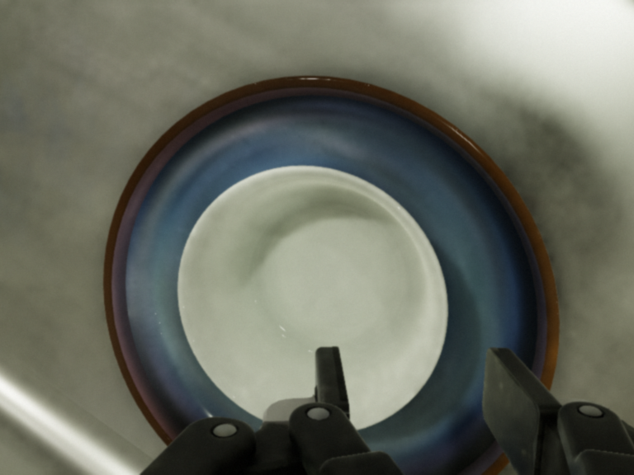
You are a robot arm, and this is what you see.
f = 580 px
Input: Estimate the distance between the camera and the small white bowl at (267, 276).
Output: 29.3 centimetres.
Input: in the picture how much farther away the point at (568, 330) is than the point at (280, 405)
Output: The point at (568, 330) is farther by 14.2 centimetres.
Input: Could you work out the distance between the point at (568, 330) and the small white bowl at (267, 276)?
Output: About 14.7 centimetres.
Input: Give the depth of the point at (311, 82) relative to the camera.
Output: About 24.9 centimetres from the camera.
Input: Depth reading at the point at (345, 405)?
Output: It's 12.8 centimetres away.
